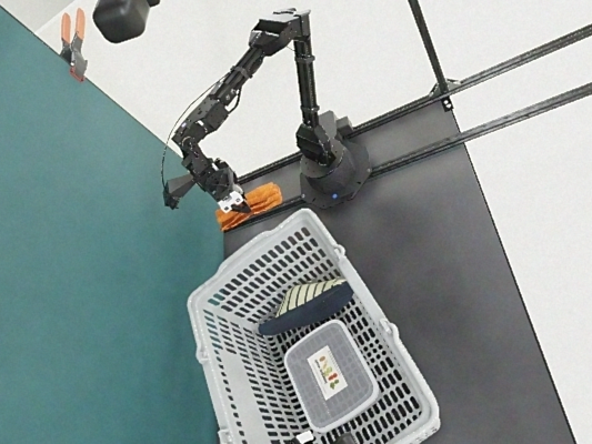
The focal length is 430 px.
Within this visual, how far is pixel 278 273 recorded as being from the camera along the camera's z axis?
948 millimetres

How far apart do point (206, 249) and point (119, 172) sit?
0.327m

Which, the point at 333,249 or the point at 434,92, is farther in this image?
the point at 434,92

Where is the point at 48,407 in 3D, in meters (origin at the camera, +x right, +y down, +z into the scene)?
(-0.412, 0.309, 0.705)

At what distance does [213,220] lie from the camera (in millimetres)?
1300

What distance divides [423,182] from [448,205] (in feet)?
0.302

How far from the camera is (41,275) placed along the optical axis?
0.770 m

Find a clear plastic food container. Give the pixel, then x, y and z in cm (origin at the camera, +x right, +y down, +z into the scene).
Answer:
[325, 355], at (6.0, 26.9, 87.6)

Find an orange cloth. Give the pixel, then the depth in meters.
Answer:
[273, 197], 0.977 meters

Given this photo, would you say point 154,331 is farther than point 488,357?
Yes

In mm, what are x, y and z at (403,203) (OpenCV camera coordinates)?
(259, -44, 1060)

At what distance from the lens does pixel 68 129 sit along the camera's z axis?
0.930m

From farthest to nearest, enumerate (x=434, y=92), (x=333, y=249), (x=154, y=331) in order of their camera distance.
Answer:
(x=434, y=92)
(x=154, y=331)
(x=333, y=249)

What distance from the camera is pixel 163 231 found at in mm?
1104

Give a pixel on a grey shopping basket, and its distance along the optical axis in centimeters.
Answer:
(250, 416), 79.1 centimeters

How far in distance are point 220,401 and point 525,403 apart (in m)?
0.523

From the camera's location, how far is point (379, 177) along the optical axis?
1134 millimetres

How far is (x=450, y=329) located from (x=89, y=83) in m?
0.988

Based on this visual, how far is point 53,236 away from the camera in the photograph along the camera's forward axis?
2.683ft

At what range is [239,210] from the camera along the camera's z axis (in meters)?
0.955
